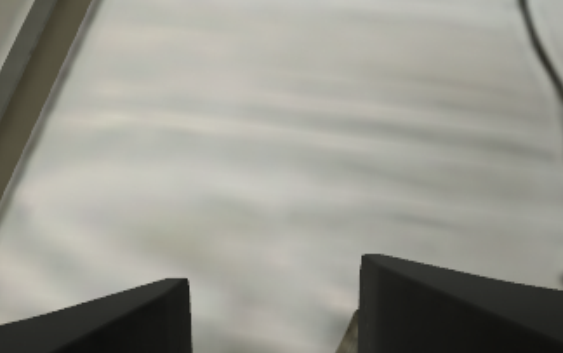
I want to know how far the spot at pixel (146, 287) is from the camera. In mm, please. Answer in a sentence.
The spot at pixel (146, 287) appears at a camera distance of 76 millimetres.
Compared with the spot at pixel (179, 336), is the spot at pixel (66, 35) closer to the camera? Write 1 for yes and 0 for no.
0
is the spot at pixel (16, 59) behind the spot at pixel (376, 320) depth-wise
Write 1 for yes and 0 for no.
1
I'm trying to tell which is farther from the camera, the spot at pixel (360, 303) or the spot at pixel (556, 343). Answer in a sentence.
Comparing how far the spot at pixel (360, 303) and the spot at pixel (556, 343) are from the camera, the farther is the spot at pixel (360, 303).
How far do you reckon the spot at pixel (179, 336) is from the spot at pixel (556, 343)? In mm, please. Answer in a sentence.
The real-world distance between the spot at pixel (179, 336) and the spot at pixel (556, 343) is approximately 56 millimetres.
